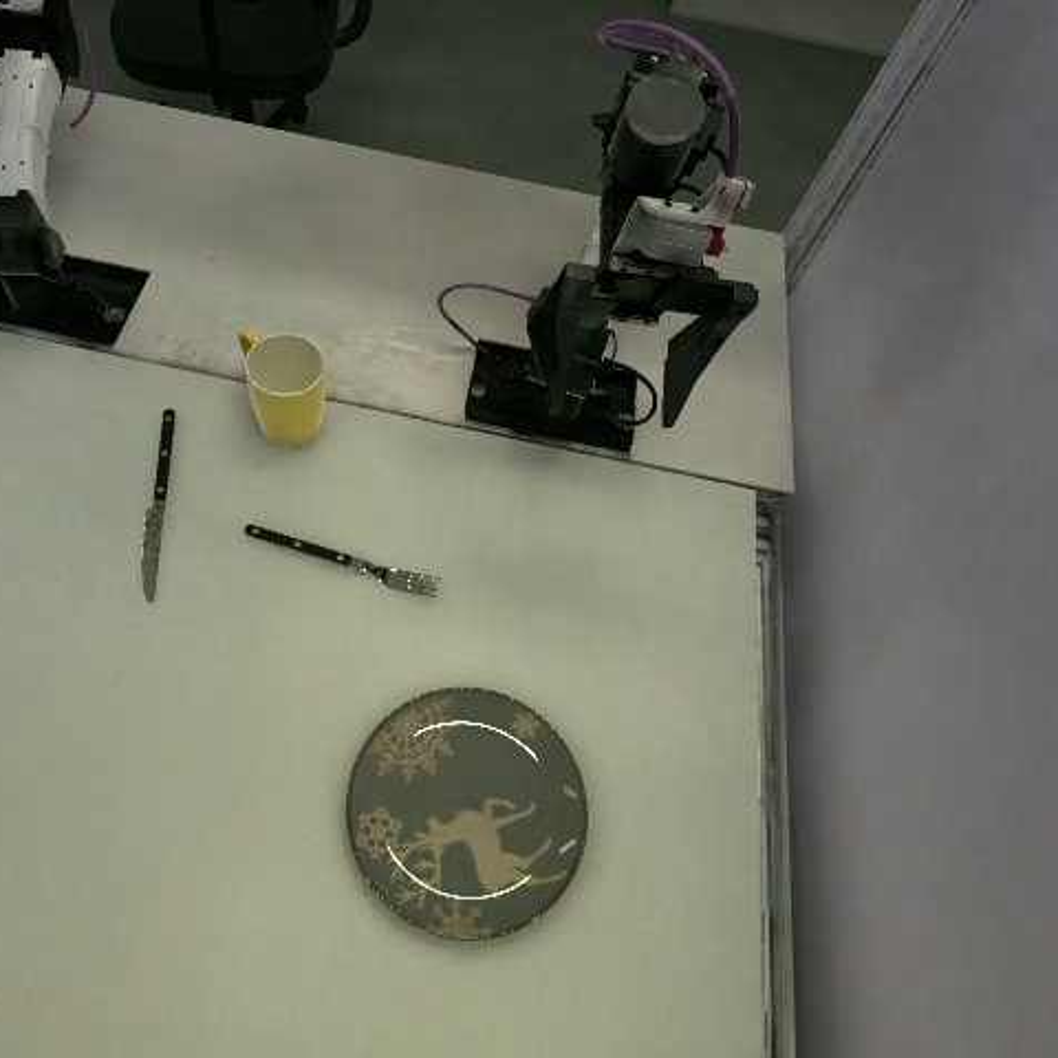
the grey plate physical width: 22cm
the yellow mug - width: 8cm
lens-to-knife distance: 85cm
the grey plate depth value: 75cm
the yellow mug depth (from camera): 93cm
